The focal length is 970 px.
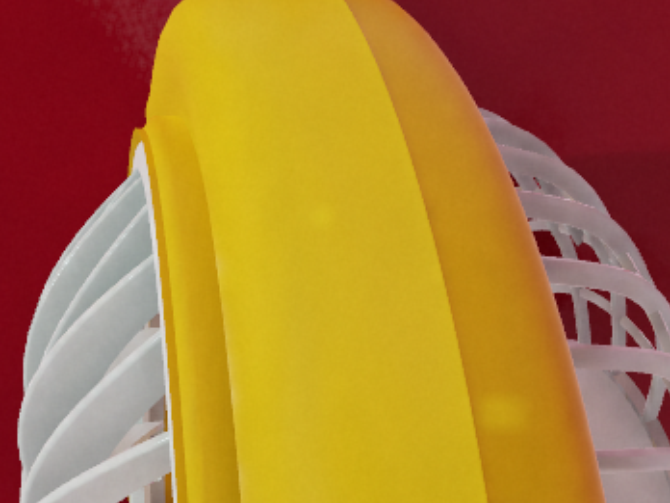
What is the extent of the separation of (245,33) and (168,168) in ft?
0.088

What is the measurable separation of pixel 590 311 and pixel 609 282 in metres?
0.230

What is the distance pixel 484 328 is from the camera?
0.091 metres

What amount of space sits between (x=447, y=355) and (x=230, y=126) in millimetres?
41

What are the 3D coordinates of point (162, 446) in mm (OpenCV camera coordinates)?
(-21, 24, 119)

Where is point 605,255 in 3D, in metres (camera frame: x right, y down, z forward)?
(0.051, 0.001, 0.179)

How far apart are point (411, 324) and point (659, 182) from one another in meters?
0.298

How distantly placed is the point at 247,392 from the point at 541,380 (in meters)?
0.028

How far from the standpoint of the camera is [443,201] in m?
0.099

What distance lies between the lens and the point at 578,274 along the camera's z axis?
12.9 cm

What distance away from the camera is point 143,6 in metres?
0.358

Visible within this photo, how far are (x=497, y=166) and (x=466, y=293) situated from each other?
23 millimetres

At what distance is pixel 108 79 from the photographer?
0.354m

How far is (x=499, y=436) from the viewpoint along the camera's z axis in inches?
3.37

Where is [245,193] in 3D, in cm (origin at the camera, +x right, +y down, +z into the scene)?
(-0.9, -0.6, 10.5)

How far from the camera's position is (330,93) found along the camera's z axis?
110mm

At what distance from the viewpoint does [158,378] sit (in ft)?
0.439

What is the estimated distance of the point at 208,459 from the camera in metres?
0.108
